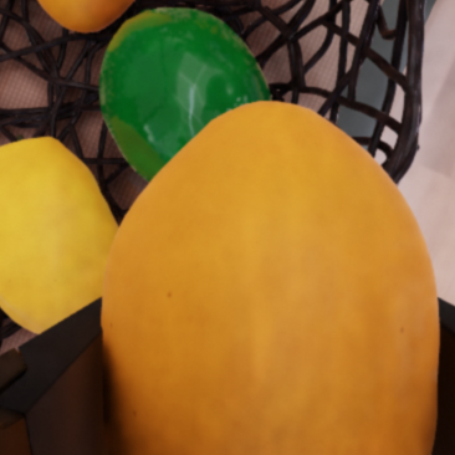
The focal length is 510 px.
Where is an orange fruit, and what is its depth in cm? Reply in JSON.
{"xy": [206, 306], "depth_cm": 6.3}
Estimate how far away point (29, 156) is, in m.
0.21
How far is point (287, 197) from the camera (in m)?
0.07
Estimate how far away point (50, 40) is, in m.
0.26
